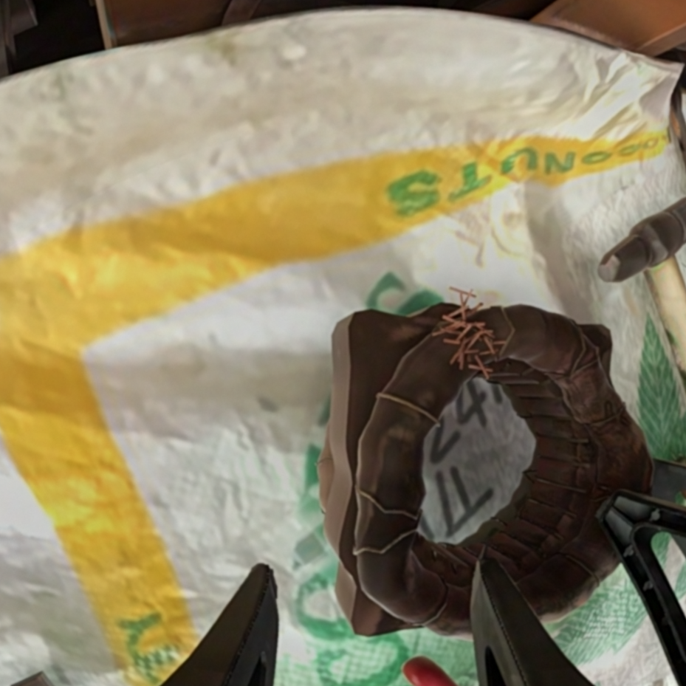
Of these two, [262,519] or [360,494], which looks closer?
[360,494]

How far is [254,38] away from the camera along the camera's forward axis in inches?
5.40

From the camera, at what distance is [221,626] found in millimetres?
74

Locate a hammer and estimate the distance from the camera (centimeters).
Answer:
(674, 304), 22.8 centimeters

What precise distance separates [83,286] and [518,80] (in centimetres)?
17.7

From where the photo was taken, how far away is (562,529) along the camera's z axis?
0.157 m

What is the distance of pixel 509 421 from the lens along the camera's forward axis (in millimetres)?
217

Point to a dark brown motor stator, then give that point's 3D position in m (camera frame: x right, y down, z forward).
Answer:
(368, 408), at (0.008, 0.020, 0.144)

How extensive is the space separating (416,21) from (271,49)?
0.053 m

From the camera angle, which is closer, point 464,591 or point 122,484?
point 464,591

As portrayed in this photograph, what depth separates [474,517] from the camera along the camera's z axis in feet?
0.677

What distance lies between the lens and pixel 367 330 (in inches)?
5.77

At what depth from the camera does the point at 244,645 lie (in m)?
0.070

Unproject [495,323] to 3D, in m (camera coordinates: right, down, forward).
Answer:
(0.044, -0.006, 0.132)

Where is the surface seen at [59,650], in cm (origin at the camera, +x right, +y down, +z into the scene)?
(-12.3, 12.6, 14.6)

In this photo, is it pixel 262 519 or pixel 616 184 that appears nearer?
pixel 262 519

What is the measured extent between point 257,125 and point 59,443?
134mm

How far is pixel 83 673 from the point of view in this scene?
148mm

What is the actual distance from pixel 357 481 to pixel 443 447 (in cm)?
8.2
